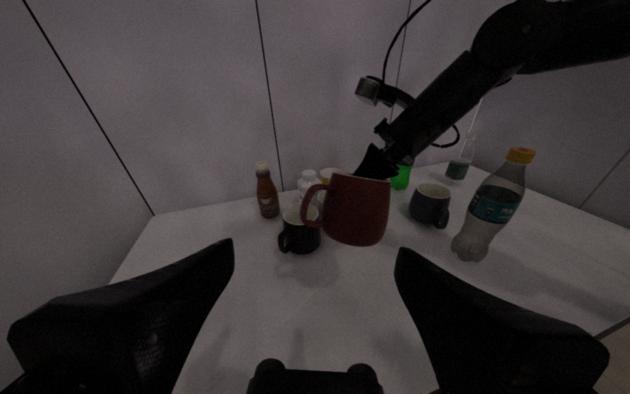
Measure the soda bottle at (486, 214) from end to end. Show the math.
Physical size ≈ 21.1 cm
Edges: (460, 259), (518, 163)
Size in pixels = √((518 − 460)² + (259 − 163)²) = 112 px
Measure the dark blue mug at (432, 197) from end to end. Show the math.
Physical size ≈ 11.5 cm
Edges: (424, 223), (437, 184)
Size in pixels = √((437 − 424)² + (223 − 184)²) = 41 px
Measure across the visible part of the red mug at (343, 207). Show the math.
Physical size ≈ 11.1 cm
Edges: (302, 200), (388, 216)
Size in pixels = √((388 − 302)² + (216 − 200)²) = 87 px
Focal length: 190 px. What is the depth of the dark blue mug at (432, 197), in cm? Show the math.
Depth = focal length × physical size / size in pixels = 190 × 11.5 / 41 = 53.3 cm
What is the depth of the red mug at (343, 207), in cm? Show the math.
Depth = focal length × physical size / size in pixels = 190 × 11.1 / 87 = 24.2 cm
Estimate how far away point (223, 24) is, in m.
0.435
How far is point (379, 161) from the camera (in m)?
0.271
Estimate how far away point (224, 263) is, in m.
0.108
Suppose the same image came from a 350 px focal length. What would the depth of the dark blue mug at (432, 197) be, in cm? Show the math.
Depth = focal length × physical size / size in pixels = 350 × 11.5 / 41 = 98.2 cm
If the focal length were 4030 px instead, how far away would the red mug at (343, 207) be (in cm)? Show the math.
Depth = focal length × physical size / size in pixels = 4030 × 11.1 / 87 = 514.2 cm
